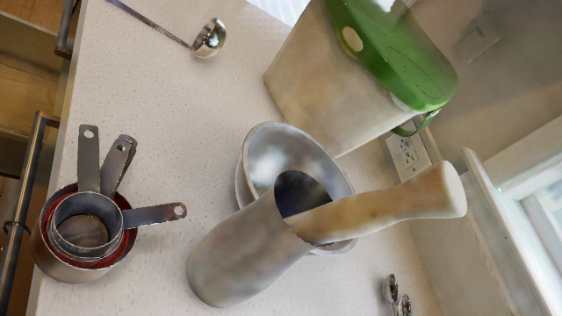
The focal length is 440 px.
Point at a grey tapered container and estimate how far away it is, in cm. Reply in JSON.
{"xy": [217, 261], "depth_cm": 42.9}
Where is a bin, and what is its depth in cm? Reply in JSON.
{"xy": [332, 73], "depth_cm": 67.4}
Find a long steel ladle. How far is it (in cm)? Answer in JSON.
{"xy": [211, 36], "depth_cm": 66.0}
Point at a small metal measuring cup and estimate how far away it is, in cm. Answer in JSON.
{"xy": [96, 223], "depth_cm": 39.6}
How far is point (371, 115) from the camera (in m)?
0.658
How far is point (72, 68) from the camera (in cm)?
55.5
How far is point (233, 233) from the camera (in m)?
0.421
